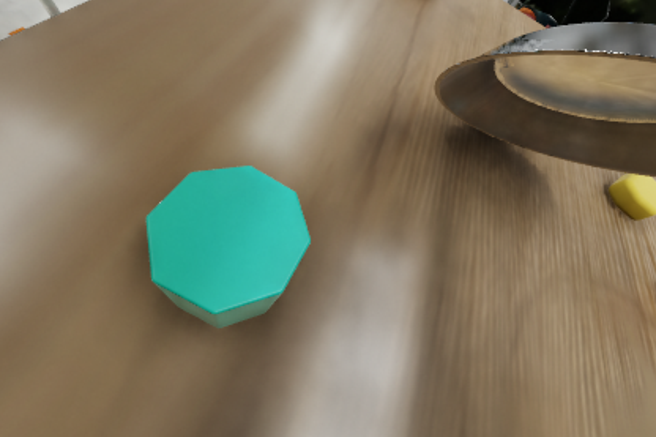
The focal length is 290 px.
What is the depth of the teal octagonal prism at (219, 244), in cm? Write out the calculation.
True size ≈ 4.1 cm
Edges: (182, 308), (263, 172)
Size in pixels = sqrt((263 - 182)^2 + (308 - 172)^2) = 158 px
Distance from the camera = focal length * true size / size in pixels = 290 * 4.1 / 158 = 7.5 cm
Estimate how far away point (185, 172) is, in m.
0.117
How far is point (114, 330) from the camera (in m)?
0.087
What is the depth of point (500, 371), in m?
0.124
